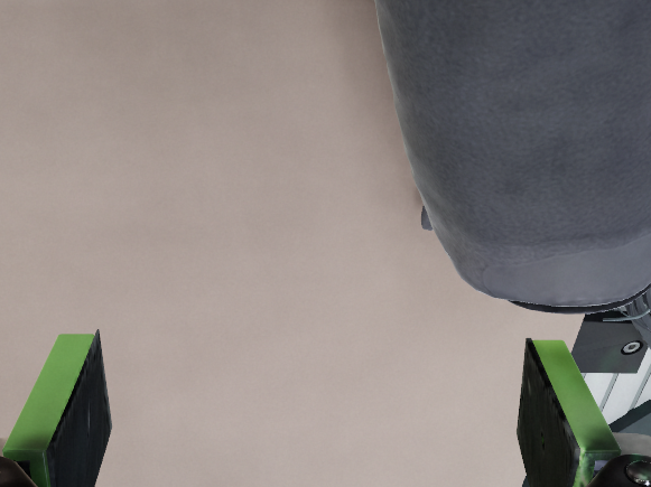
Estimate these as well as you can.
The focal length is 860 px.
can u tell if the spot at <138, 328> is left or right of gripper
Left
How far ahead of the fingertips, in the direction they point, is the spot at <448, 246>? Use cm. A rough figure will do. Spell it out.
Eleven centimetres
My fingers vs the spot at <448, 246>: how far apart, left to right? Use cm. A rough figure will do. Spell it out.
Five centimetres right
